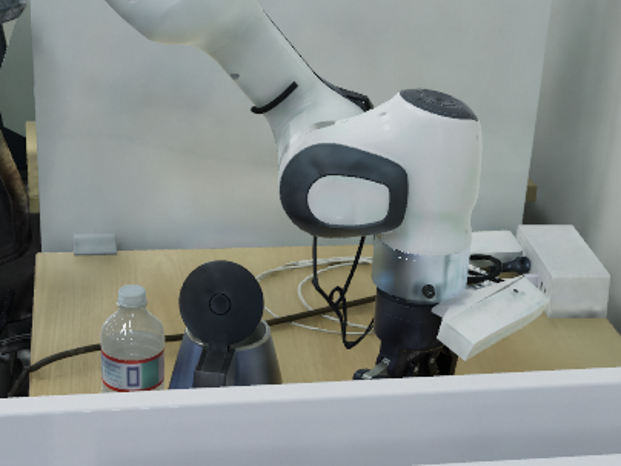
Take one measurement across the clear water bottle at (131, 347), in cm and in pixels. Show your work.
Real size ≈ 6.1 cm
Edge pixels: (101, 348), (164, 346)
Size in the image = √((164 − 101)² + (348 − 346)²) = 63 px
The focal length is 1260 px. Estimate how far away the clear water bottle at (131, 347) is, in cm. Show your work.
Depth = focal length × real size ÷ size in the image = 1260 × 6.1 ÷ 63 = 122.0 cm
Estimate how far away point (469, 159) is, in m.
1.09
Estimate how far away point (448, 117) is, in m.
1.07
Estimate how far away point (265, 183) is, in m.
1.81
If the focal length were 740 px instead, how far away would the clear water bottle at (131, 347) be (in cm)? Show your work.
Depth = focal length × real size ÷ size in the image = 740 × 6.1 ÷ 63 = 71.7 cm
